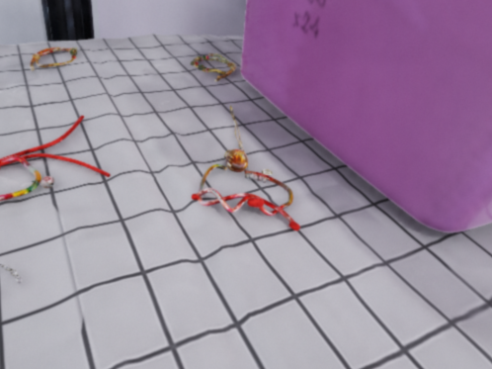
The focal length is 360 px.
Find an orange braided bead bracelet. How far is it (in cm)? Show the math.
Position in the image: (73, 50)
Opposite edges: (30, 61), (77, 53)
Span in pixels = √((77 − 30)² + (61 − 53)²) = 48 px
Physical span ≈ 5.8 cm
Depth = focal length × physical span / span in pixels = 360 × 5.8 / 48 = 43.5 cm
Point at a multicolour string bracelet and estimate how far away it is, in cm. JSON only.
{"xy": [44, 181], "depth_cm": 26.6}
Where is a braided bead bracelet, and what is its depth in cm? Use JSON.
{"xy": [231, 65], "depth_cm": 48.9}
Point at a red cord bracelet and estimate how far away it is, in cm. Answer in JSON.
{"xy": [234, 156], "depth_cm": 30.1}
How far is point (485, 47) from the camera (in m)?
0.194
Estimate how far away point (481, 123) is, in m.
0.206
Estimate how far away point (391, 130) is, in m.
0.260
